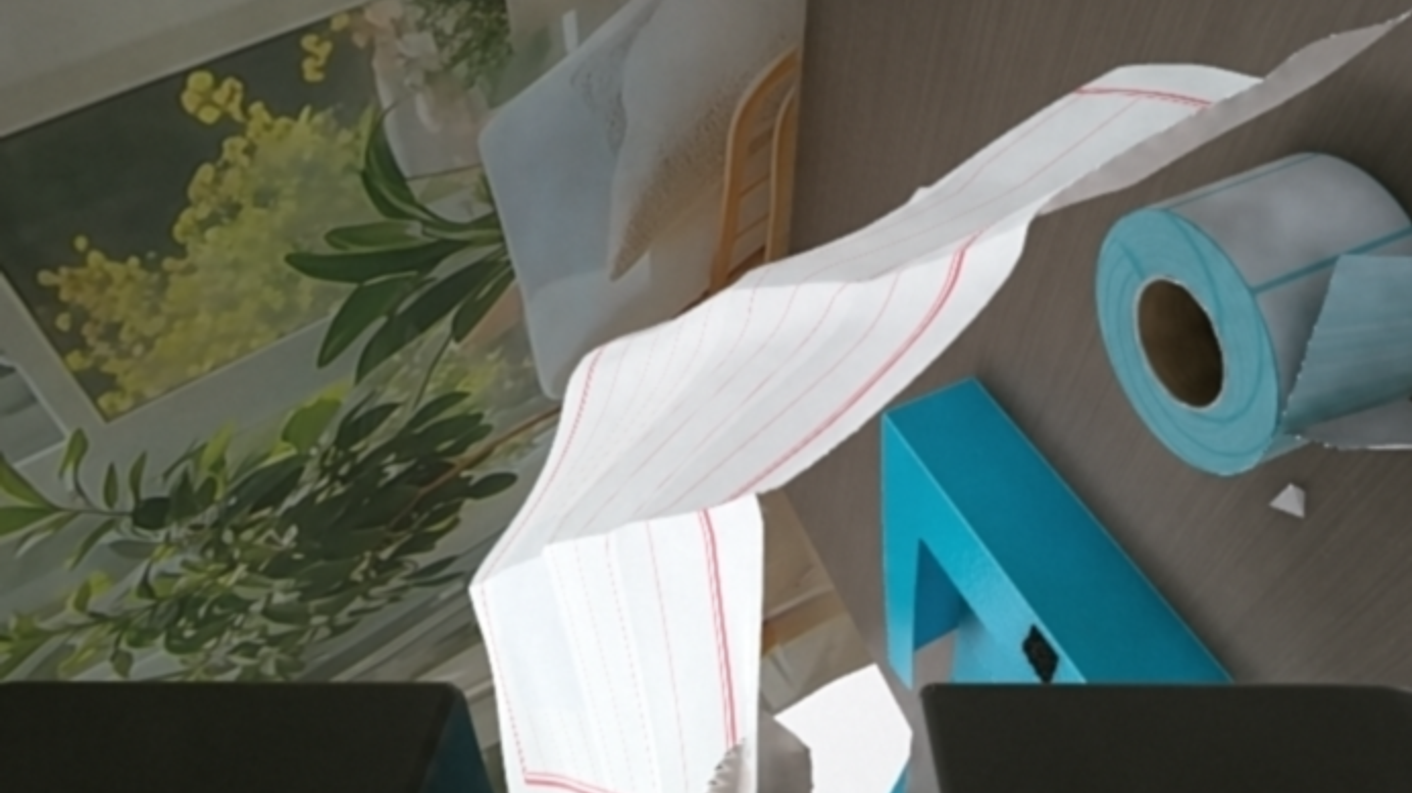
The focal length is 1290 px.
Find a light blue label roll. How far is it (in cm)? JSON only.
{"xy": [1323, 253], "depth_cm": 36.9}
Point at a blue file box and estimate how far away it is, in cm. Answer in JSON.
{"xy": [994, 496], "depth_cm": 64.1}
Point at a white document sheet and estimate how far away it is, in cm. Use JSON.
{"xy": [596, 545], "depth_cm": 20.4}
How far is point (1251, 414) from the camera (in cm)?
37.8
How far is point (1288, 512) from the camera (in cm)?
48.3
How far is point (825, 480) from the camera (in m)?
1.051
